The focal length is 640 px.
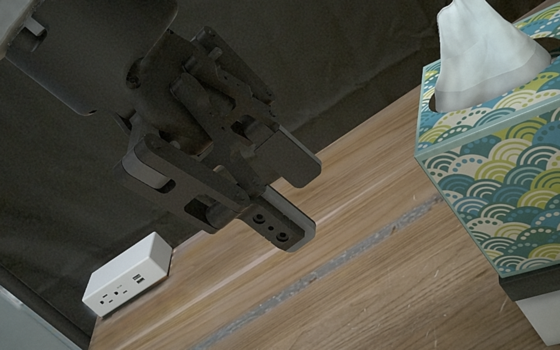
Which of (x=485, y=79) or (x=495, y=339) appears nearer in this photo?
(x=485, y=79)

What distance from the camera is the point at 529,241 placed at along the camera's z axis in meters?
0.434

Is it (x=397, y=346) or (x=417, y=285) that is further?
(x=417, y=285)

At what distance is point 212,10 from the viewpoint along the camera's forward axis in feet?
2.835

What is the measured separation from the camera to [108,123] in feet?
3.063

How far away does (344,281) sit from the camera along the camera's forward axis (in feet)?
2.350

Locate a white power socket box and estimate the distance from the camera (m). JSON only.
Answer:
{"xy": [105, 284], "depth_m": 0.992}

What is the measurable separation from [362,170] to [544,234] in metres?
0.443

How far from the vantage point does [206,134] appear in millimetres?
313

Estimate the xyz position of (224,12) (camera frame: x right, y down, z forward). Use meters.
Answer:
(-0.075, -0.219, 0.867)

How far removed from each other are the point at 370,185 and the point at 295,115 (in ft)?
0.608

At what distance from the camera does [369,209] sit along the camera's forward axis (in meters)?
0.787

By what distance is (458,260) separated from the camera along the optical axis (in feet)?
2.069

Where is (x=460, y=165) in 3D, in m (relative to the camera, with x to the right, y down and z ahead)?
(0.115, -0.006, 0.409)

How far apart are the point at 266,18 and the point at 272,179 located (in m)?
0.257

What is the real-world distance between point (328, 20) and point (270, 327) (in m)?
0.426

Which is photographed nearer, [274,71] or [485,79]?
[485,79]

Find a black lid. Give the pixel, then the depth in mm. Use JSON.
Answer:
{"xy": [532, 285], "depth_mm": 460}

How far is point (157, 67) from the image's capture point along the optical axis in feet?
1.024
